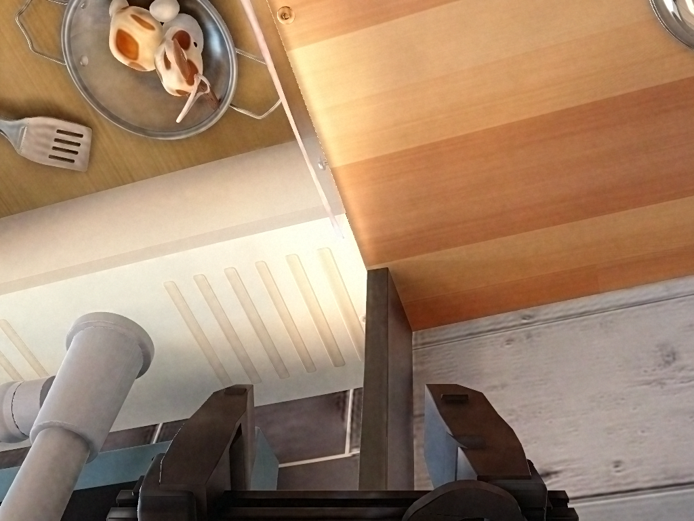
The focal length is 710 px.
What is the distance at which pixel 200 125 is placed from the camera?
405 mm

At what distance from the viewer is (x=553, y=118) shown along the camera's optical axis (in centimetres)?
31.1

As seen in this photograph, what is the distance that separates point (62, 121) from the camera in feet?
1.415

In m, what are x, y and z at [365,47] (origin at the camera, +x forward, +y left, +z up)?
(0.297, -0.008, 0.090)

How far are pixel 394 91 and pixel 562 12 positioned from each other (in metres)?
0.075

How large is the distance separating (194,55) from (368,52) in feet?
0.396

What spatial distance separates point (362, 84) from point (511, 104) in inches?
2.57

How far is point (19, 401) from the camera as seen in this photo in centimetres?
37.0

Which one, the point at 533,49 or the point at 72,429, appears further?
the point at 72,429

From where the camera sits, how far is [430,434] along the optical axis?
0.186 m

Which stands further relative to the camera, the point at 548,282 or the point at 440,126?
the point at 548,282

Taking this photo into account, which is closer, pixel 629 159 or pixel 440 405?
pixel 440 405

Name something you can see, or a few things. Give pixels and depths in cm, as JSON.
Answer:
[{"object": "slotted spatula", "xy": [41, 139], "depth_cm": 43.6}, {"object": "tap spout", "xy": [62, 452], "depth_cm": 33.5}]

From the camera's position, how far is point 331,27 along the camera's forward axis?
0.962 feet

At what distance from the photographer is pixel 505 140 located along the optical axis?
0.318 metres

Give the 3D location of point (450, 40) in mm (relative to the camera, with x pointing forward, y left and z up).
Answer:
(293, -43, 91)

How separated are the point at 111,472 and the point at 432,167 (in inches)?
9.10

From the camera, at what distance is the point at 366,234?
353mm
